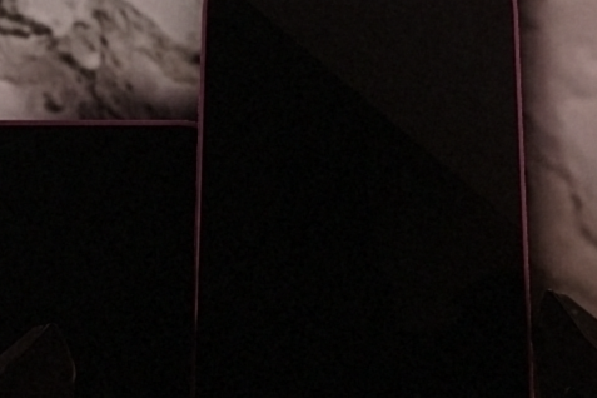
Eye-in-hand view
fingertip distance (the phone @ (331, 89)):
0.050 m.
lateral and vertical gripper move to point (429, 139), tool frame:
Right: 0.029 m, up: 0.024 m.
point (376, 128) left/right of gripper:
Right.
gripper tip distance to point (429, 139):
0.047 m.
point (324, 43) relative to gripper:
Right: 0.007 m, up: 0.041 m, forward: 0.044 m.
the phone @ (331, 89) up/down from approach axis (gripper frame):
Up: 0.032 m.
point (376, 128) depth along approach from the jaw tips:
0.032 m.
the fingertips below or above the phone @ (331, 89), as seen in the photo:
Below.
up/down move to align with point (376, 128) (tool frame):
Up: 0.026 m.
